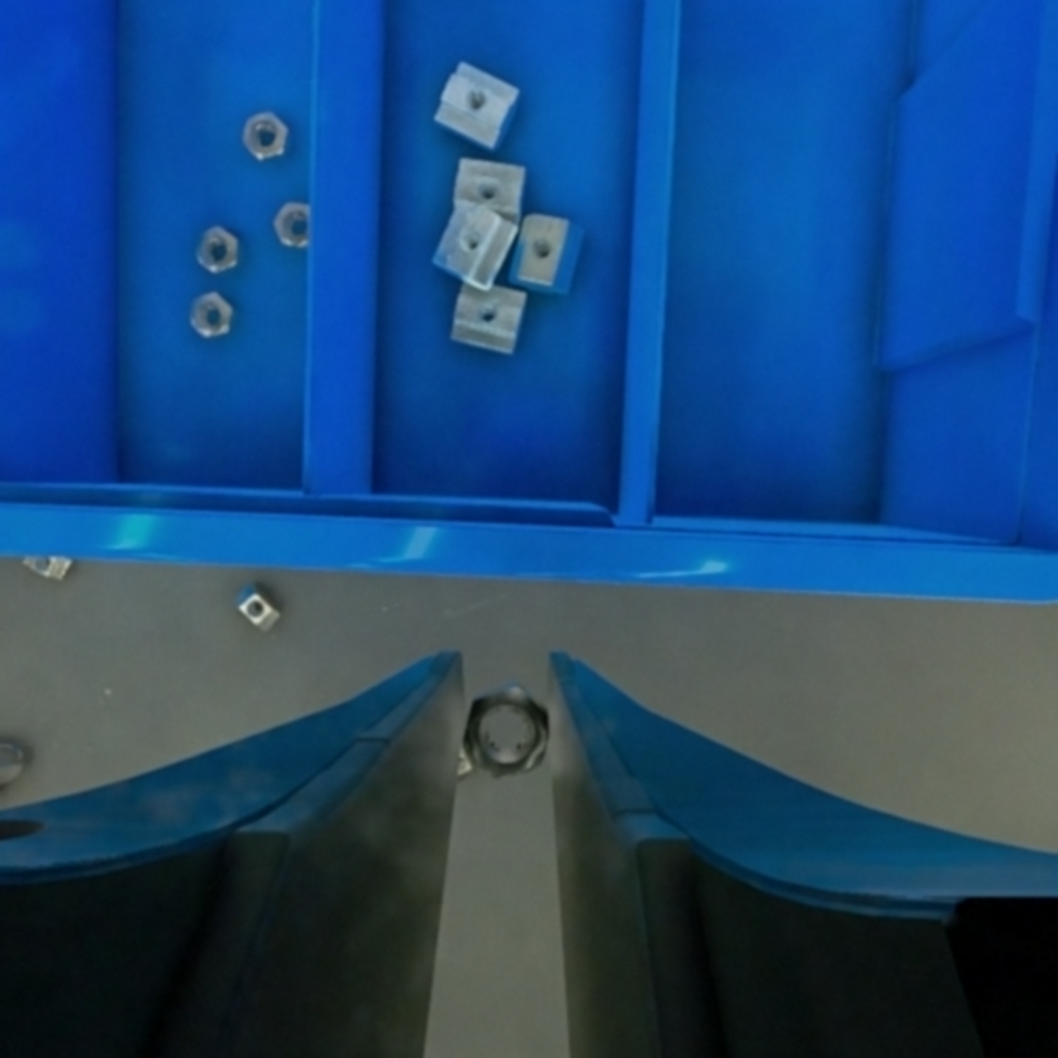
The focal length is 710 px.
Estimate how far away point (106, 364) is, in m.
0.222
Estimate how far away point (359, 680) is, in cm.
23.8
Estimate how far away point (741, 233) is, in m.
0.220
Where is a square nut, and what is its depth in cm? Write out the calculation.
Pixel: (457, 242)
Edge pixels: (458, 277), (490, 211)
Span in pixels = sqrt((490 - 458)^2 + (277 - 211)^2) = 73 px
Real span: about 2.0 cm
Depth = focal length * real span / span in pixels = 710 * 2.0 / 73 = 19.5 cm
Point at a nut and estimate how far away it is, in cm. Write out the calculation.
Pixel: (493, 104)
Edge pixels: (444, 90), (510, 123)
Span in pixels = sqrt((510 - 444)^2 + (123 - 90)^2) = 74 px
Real span: about 2.1 cm
Depth = focal length * real span / span in pixels = 710 * 2.1 / 74 = 20.1 cm
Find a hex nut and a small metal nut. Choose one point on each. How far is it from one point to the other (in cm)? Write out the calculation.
Hex nut: pixel (538, 731), depth: about 10.6 cm
Small metal nut: pixel (237, 258), depth: about 22.0 cm
Gap in the image plane: about 14.6 cm
Depth gap = 22.0 - 10.6 = 11.4 cm
Straight-line distance = sqrt(gap in the image plane^2 + depth gap^2) = sqrt(14.6^2 + 11.4^2) = 18.5 cm
